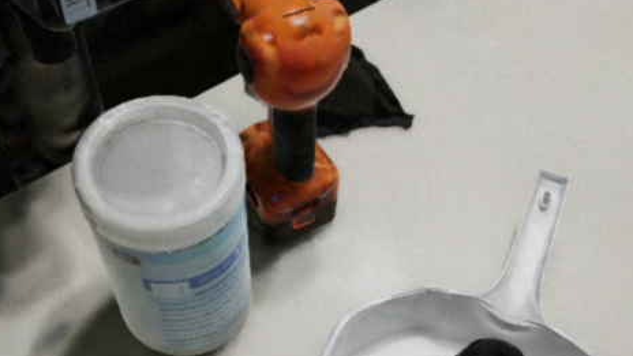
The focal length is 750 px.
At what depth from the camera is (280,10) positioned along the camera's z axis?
0.485 meters

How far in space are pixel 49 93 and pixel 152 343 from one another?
25.4 centimetres

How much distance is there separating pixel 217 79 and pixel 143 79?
0.660ft

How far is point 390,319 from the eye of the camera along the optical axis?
615mm

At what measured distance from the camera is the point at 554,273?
67.4 centimetres

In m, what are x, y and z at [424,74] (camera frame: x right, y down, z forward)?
(0.116, -0.111, 0.801)

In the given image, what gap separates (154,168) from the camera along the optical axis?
47.9cm

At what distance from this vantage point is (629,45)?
839 millimetres

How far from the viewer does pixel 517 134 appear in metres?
0.761

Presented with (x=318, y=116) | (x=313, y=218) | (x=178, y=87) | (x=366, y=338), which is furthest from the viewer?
(x=178, y=87)

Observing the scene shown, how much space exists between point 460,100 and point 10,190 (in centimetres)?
110.8

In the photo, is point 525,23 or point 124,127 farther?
point 525,23

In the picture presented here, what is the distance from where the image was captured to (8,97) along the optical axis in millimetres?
672

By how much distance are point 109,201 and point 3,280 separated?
0.242m

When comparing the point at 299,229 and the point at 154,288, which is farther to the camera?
the point at 299,229

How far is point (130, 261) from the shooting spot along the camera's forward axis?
481mm

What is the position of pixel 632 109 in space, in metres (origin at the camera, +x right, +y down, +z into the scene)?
(0.328, -0.071, 0.786)
